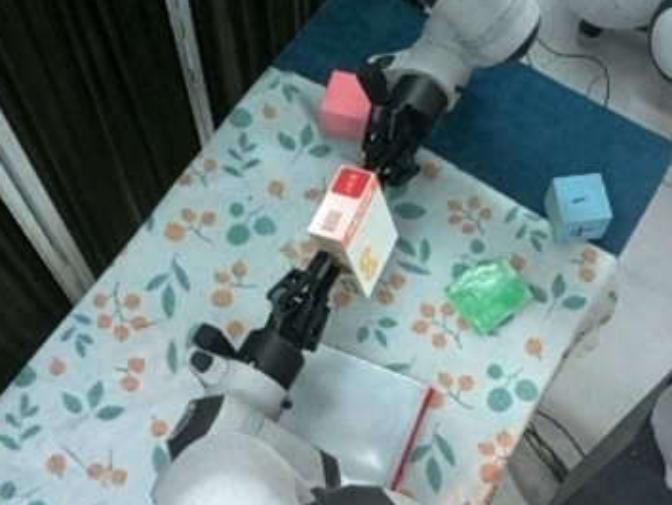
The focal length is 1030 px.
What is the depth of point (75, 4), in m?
1.377
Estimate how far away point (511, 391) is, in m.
1.359
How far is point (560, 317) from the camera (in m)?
1.403
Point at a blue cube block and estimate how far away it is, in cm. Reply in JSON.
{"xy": [589, 210], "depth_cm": 139.3}
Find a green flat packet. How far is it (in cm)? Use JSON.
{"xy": [486, 296], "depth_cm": 140.3}
